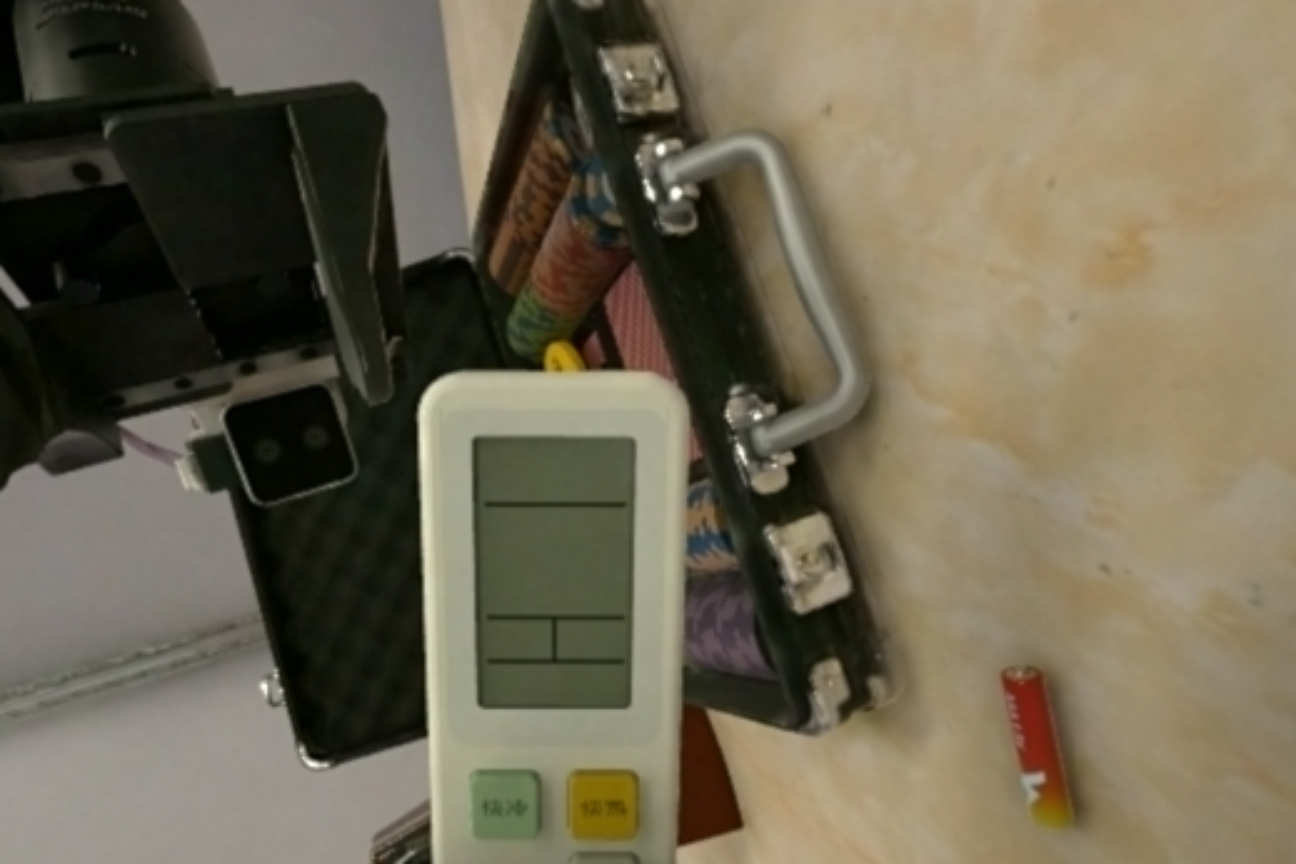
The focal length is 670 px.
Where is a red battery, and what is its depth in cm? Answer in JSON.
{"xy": [1040, 792], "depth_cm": 18.4}
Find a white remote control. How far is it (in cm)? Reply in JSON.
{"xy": [595, 615], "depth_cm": 9.2}
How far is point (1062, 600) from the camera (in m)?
0.174
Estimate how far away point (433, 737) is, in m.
0.094
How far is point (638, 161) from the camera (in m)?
0.238
